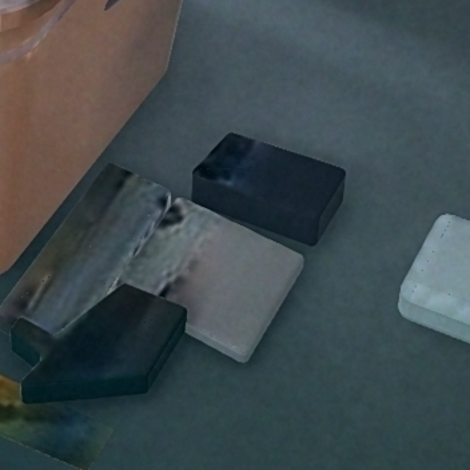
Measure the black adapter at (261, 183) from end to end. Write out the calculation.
Physical size ≈ 8.6 cm
Opposite edges: (200, 161), (336, 210)
Size in the image = sqrt((336 - 200)^2 + (210 - 161)^2) = 145 px
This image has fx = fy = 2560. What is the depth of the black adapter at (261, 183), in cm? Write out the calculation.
Depth = focal length * physical size / size in the image = 2560 * 8.6 / 145 = 151.8 cm
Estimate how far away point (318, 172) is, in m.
1.529
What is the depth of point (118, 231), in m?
1.517
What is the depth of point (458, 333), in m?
1.473
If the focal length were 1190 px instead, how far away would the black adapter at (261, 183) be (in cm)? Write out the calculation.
Depth = focal length * physical size / size in the image = 1190 * 8.6 / 145 = 70.6 cm
